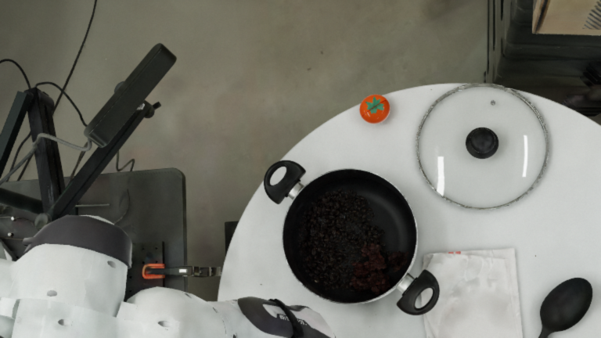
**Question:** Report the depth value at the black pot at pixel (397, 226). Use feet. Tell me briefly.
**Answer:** Approximately 5.0 ft.

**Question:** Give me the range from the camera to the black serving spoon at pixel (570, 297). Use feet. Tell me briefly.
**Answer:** Roughly 4.7 ft.

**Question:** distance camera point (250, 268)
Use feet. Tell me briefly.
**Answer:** Estimated at 5.1 ft.

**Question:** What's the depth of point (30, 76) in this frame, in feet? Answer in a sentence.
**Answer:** I'd say 8.4 ft.

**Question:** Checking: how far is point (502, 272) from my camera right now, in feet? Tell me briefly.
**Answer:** Roughly 4.8 ft from the viewpoint.

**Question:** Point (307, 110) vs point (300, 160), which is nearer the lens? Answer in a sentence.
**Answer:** Pretty sure it's point (300, 160).

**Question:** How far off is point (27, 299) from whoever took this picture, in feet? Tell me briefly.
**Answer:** Roughly 2.8 ft from the viewpoint.

